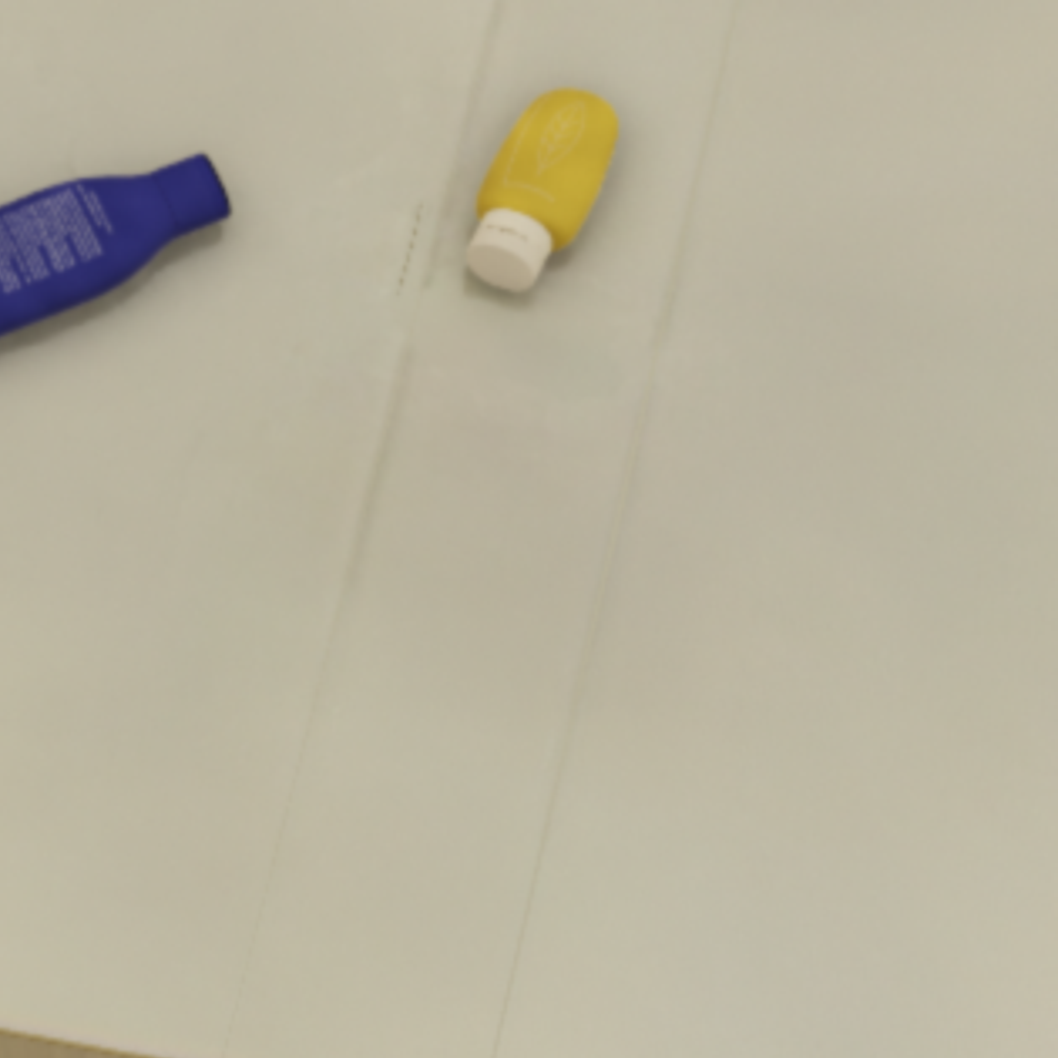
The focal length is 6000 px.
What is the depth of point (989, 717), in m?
2.34
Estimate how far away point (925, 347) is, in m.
2.44
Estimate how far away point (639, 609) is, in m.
2.38
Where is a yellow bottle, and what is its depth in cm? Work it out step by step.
Position in the image: (529, 193)
Edge pixels: (490, 163), (587, 211)
Size in pixels = sqrt((587 - 490)^2 + (211 - 163)^2) = 108 px
Real size: about 4.5 cm
Distance = focal length * real size / size in pixels = 6000 * 4.5 / 108 = 250.0 cm
